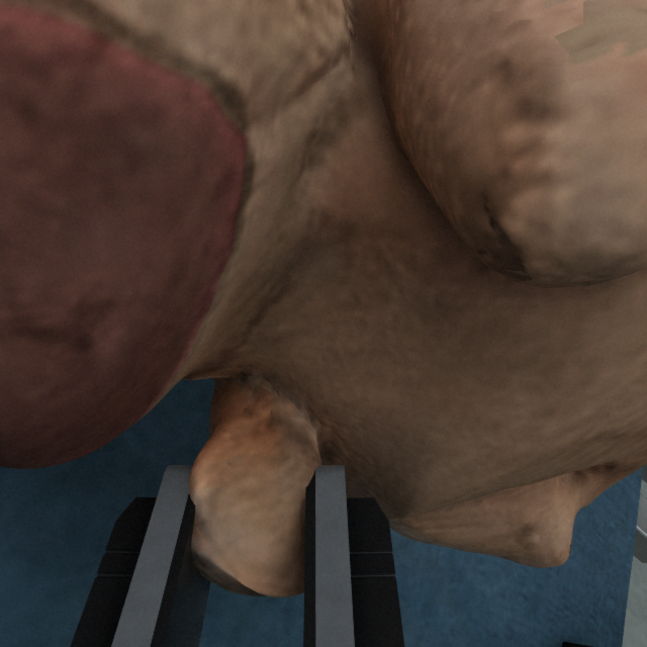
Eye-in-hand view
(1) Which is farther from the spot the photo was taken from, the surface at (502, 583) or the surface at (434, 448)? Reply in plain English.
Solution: Looking at the surface at (502, 583) and the surface at (434, 448), the one further back is the surface at (502, 583).
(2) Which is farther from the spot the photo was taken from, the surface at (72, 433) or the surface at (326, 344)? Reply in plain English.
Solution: Looking at the surface at (72, 433) and the surface at (326, 344), the one further back is the surface at (326, 344).
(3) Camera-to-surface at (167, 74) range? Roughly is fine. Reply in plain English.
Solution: The surface at (167, 74) is at a depth of 6 cm.
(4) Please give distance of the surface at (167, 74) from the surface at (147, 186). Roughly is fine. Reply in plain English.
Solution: The distance separating the surface at (167, 74) and the surface at (147, 186) is roughly 1 cm.
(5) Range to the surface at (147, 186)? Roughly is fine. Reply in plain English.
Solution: By my estimate, the surface at (147, 186) is 6 cm from the camera.
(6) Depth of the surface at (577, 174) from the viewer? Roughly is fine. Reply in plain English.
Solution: By my estimate, the surface at (577, 174) is 5 cm from the camera.
